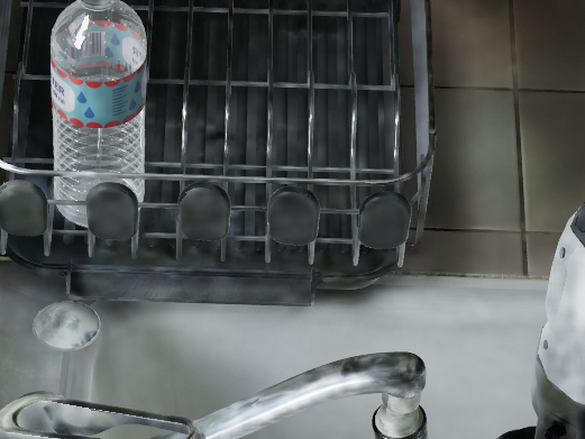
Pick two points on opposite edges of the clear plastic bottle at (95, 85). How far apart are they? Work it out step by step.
True span ~ 6.3 cm
Endpoints: (51, 85), (145, 85)
Span in the image = 145 - 51 = 94 px
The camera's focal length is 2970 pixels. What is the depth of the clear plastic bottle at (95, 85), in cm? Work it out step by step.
Depth = focal length * true span / span in the image = 2970 * 6.3 / 94 = 199.1 cm
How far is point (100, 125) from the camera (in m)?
2.000
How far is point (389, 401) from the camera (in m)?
1.816
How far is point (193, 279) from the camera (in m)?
2.069
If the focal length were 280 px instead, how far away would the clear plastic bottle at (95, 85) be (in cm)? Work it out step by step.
Depth = focal length * true span / span in the image = 280 * 6.3 / 94 = 18.8 cm
